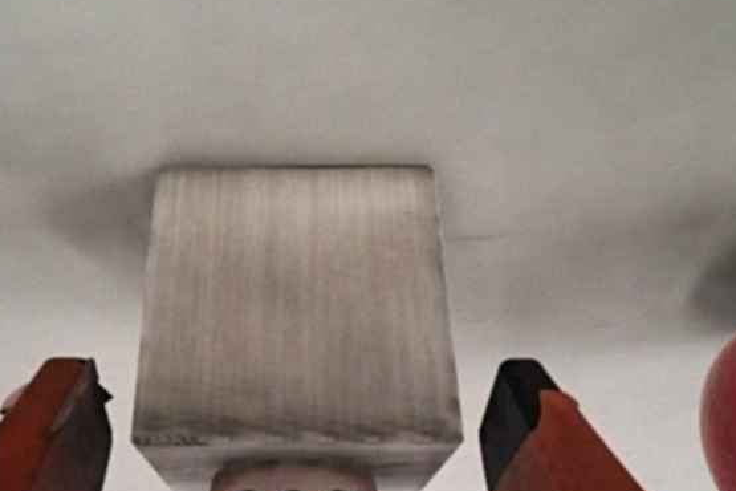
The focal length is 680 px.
Operator: How far must the jaws travel forward to reach the level of point (573, 243)?
a. 1.4 inches b. 5.2 inches c. 3.4 inches d. 2.2 inches
Robot: a
Operator: What is the remaining forward travel for the fingers to reach point (377, 133)?
a. 0.9 inches b. 1.9 inches
Robot: a
Operator: Is the arm lined up on point (573, 243), give or take 1 inch?
a. Yes b. No
Robot: b
Operator: So if I just push forward from here, do I pass within 0.7 inches of point (377, 133)?
a. No b. Yes
Robot: a
